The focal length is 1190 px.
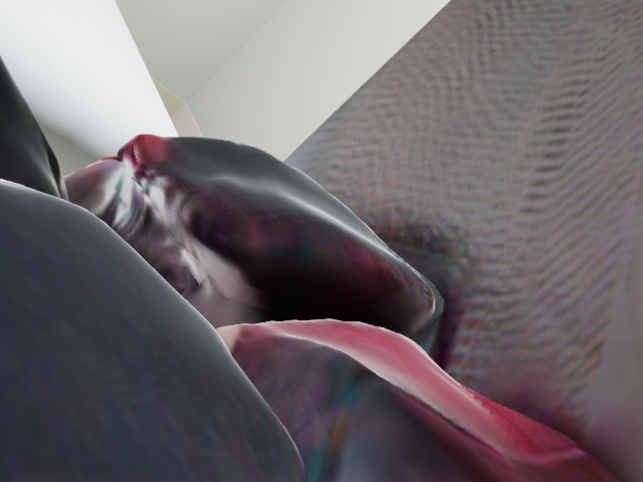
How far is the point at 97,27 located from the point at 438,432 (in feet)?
6.871

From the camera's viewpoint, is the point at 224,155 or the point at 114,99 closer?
the point at 224,155

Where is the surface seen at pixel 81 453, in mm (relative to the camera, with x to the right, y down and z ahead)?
(-50, 44, 249)

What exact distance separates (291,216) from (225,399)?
13.8 centimetres

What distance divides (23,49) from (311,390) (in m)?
1.679

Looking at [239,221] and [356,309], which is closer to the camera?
[239,221]

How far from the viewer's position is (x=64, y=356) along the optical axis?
26.5cm

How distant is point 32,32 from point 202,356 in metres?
1.757

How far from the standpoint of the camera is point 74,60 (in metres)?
2.034

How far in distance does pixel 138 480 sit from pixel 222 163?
229mm

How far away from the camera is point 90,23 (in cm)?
229.2

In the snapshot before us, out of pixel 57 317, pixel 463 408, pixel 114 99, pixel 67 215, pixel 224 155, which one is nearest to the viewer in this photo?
pixel 57 317

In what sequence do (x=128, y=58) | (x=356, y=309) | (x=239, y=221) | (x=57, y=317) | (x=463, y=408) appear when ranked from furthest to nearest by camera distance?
(x=128, y=58) → (x=356, y=309) → (x=239, y=221) → (x=463, y=408) → (x=57, y=317)

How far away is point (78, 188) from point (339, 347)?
0.490 feet

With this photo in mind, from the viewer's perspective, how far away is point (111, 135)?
6.606ft

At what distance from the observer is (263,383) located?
0.341 m

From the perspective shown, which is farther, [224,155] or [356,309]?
[224,155]

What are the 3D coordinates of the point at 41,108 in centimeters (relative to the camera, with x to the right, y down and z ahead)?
(-45.2, -21.3, 192.5)

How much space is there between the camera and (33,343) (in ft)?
0.858

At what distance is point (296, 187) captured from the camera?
48.6cm

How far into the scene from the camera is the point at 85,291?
286 millimetres

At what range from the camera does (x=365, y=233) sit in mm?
495

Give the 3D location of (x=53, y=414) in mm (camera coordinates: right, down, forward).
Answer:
(-56, 37, 251)
